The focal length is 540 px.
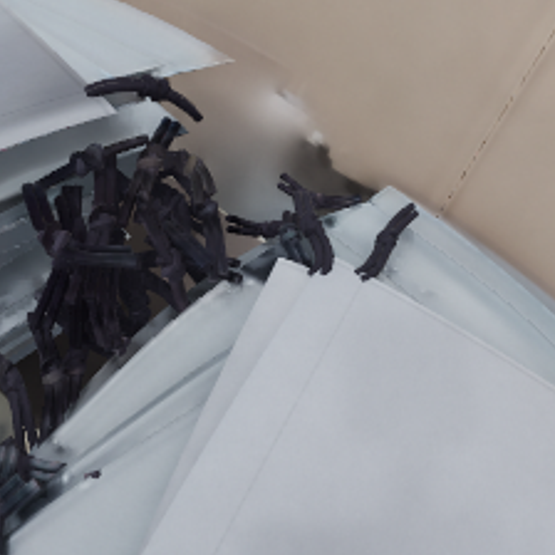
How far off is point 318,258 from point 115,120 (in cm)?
9.9

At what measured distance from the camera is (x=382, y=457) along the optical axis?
0.527 feet

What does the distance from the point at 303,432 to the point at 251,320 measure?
4.5 centimetres

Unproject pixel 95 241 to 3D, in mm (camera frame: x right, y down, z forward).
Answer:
(-59, -14, 172)

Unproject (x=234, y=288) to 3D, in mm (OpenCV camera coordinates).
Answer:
(-17, 4, 212)

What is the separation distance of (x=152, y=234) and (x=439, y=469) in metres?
0.124

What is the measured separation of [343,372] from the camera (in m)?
0.178

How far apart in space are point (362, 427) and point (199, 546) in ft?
0.213

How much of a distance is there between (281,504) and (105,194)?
117 millimetres

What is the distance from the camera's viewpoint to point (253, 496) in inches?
5.68

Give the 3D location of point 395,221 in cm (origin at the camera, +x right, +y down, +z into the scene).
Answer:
(5.2, -2.6, 23.9)

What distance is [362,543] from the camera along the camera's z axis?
141 mm

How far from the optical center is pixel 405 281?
24.0 cm

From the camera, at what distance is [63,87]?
17.3cm

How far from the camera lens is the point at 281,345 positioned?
17.9 cm

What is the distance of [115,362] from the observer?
7.63 inches

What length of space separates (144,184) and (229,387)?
0.250ft

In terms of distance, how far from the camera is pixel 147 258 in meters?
0.224

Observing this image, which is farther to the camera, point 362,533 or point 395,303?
point 395,303
